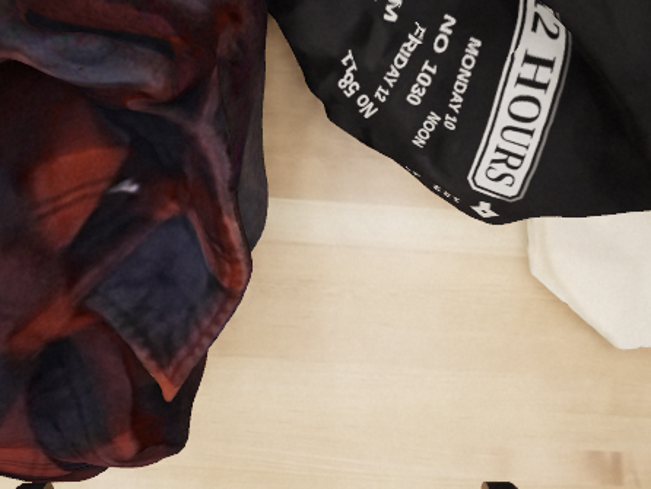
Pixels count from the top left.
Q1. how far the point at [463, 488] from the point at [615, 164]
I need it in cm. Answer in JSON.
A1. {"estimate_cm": 26.1}

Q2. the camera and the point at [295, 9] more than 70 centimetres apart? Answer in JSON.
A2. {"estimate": false}

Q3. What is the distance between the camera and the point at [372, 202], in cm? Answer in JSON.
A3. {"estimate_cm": 38.8}

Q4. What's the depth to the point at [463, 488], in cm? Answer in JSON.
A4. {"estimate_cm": 44.1}

